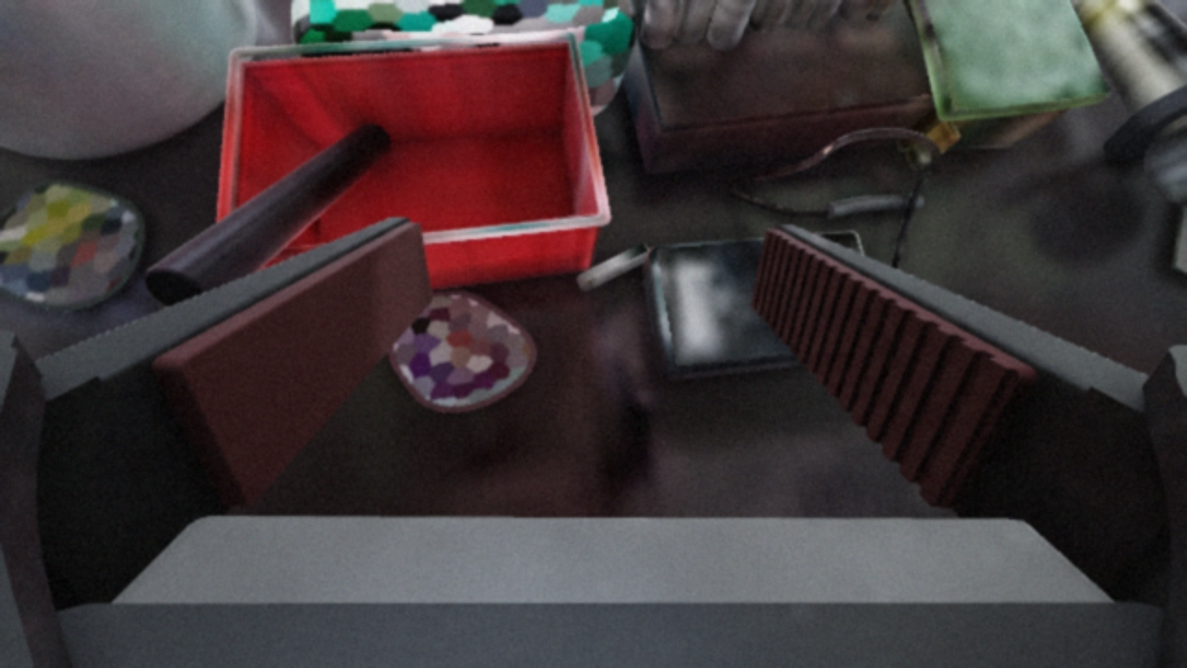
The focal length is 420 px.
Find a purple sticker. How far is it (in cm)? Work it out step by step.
Pixel: (475, 364)
Opposite edges: (425, 406), (499, 310)
Span in the image = √((499 - 425)² + (406 - 310)²) = 121 px
Real span ≈ 5.5 cm
Depth = focal length × real span / span in the image = 420 × 5.5 / 121 = 19.1 cm
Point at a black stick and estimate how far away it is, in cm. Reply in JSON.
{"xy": [318, 179], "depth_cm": 16.0}
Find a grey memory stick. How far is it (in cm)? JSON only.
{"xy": [616, 266], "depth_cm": 20.3}
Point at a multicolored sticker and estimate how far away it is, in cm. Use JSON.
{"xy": [62, 271], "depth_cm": 19.1}
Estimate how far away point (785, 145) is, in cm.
22.7
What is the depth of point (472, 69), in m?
0.186
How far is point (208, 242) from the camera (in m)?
0.119
